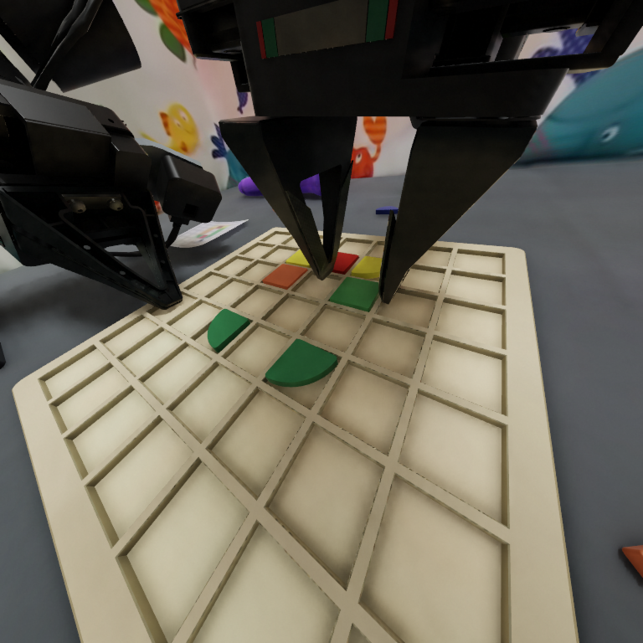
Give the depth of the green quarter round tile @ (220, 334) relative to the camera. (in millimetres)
109
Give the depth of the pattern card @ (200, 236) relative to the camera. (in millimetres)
258
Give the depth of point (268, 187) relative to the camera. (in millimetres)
79
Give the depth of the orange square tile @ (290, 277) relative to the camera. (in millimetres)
141
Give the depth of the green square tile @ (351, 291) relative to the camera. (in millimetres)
119
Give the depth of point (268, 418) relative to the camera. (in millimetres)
78
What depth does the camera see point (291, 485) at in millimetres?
62
